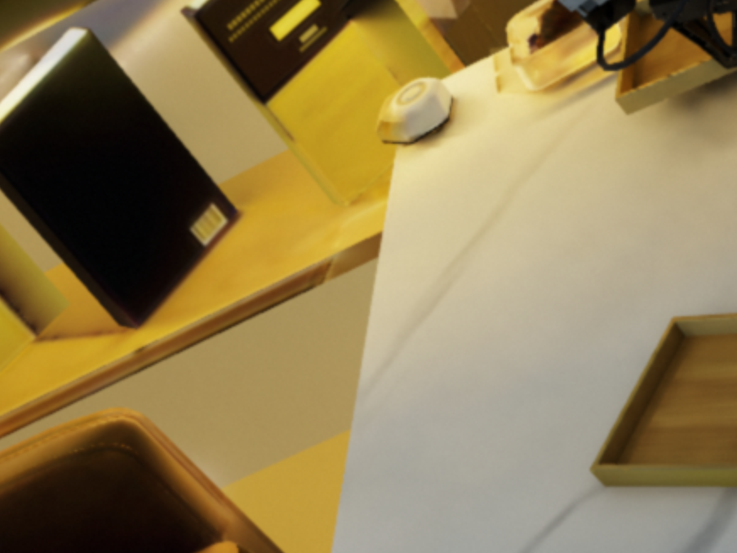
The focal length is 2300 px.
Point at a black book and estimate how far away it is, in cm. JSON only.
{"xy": [78, 127], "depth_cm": 232.9}
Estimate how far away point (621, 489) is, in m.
1.55
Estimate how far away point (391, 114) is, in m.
2.09
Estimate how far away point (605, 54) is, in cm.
201.7
